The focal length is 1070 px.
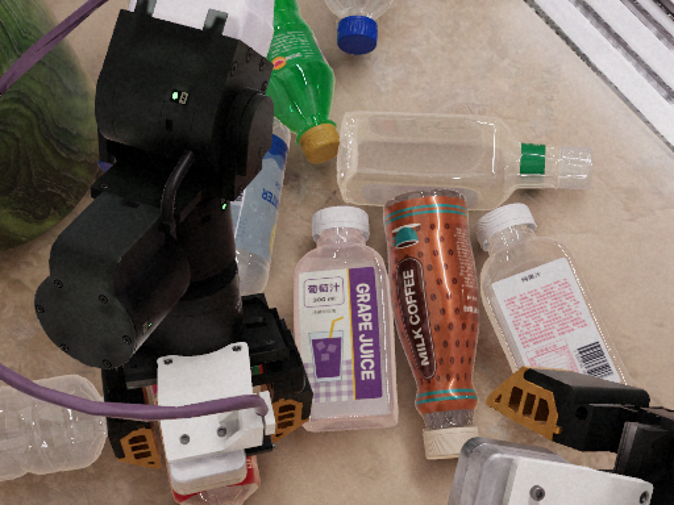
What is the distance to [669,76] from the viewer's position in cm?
80.7

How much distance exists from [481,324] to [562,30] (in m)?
0.250

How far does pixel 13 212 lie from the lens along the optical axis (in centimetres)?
76.8

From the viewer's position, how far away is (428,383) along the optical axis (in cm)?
69.9

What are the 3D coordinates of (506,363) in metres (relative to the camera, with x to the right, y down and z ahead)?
(0.116, 0.076, 0.735)

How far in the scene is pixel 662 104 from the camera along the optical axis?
2.623 feet

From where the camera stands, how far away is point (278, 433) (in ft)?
2.260

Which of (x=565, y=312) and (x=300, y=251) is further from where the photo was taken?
(x=300, y=251)

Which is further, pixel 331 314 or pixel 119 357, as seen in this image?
pixel 331 314

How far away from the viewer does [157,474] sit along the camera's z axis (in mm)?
743

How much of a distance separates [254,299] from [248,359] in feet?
0.215

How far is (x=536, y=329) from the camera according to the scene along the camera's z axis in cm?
69.9

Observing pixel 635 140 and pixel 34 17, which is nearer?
pixel 34 17

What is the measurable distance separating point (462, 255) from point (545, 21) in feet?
0.800

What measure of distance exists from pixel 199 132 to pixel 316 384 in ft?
0.791

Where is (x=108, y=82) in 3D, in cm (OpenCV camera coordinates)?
(-11.3, -8.5, 53.2)

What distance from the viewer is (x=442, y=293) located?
2.288 feet
